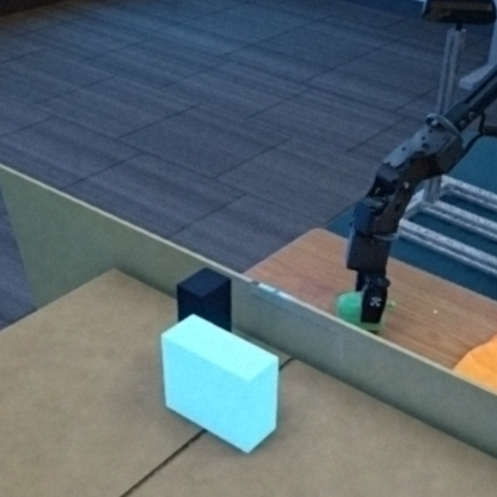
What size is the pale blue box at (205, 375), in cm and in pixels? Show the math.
True size ≈ 10.9 cm
Endpoints: (162, 353), (275, 411)
Size in the image = √((275 - 162)² + (411 - 353)²) = 127 px
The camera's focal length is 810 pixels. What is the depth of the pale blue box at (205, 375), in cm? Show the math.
Distance from the camera = focal length · true size / size in the image = 810 · 10.9 / 127 = 69.5 cm
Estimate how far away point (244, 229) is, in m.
2.67
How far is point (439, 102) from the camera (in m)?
1.21
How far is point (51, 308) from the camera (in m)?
0.84
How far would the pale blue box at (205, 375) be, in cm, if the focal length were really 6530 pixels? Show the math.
Distance from the camera = focal length · true size / size in the image = 6530 · 10.9 / 127 = 560.4 cm
